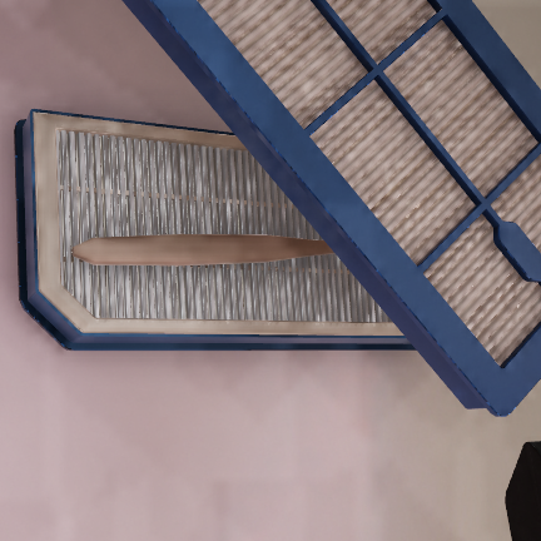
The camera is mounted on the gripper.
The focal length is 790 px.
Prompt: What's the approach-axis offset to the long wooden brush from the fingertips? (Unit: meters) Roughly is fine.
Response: about 0.15m

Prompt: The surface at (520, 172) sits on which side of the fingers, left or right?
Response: right

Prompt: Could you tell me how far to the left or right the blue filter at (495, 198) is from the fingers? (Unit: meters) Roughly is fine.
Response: 0.08m right

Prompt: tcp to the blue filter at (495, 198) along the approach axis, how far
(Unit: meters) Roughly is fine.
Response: about 0.13m

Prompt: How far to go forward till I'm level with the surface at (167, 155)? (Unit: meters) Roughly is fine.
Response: about 0.19m

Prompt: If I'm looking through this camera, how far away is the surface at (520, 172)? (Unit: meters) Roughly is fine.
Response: about 0.25m

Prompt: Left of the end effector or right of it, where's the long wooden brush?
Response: left

